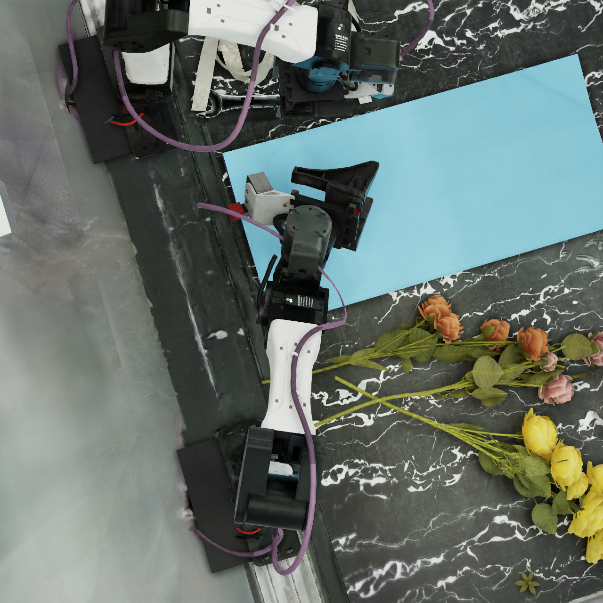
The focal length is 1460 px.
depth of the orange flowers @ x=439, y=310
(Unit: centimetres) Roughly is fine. 209 cm.
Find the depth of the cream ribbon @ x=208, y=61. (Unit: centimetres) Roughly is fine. 211 cm.
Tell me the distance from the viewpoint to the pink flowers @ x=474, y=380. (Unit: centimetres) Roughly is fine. 205 cm.
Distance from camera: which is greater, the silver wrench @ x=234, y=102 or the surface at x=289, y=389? The silver wrench @ x=234, y=102.
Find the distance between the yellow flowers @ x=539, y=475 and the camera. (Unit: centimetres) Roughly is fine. 206 cm.
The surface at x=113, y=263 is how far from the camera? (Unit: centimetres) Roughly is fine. 209 cm.
